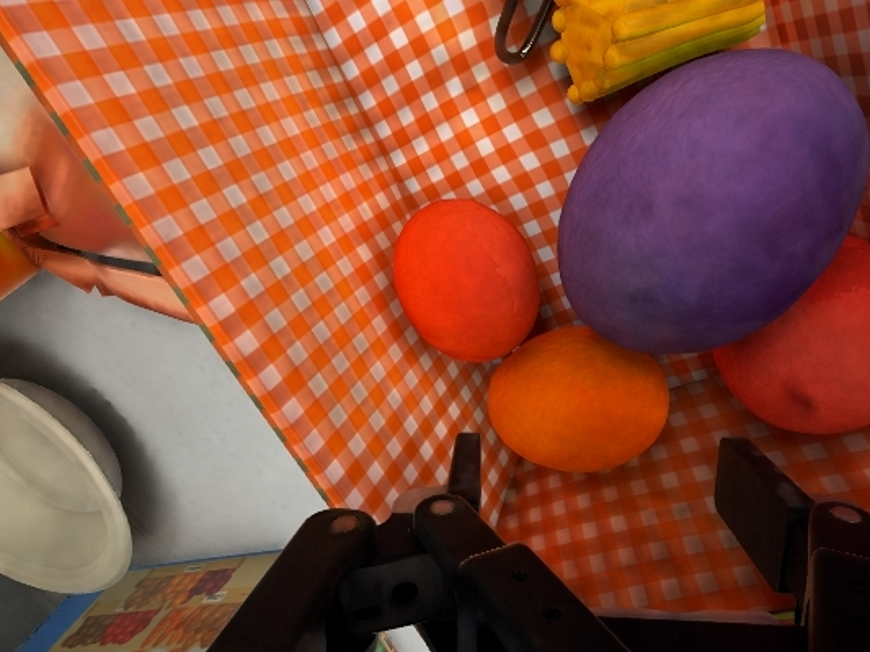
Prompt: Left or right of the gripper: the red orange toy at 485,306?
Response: Should be left.

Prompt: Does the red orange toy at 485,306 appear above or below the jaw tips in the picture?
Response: In the picture, the red orange toy at 485,306 is above the jaw tips.

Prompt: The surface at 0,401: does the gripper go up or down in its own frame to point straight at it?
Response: Move down.

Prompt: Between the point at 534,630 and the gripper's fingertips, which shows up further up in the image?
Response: The gripper's fingertips are further up in the image.

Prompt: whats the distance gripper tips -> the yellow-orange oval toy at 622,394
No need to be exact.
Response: It measures 2 cm.

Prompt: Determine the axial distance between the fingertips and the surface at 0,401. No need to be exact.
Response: The surface at 0,401: 10 cm.

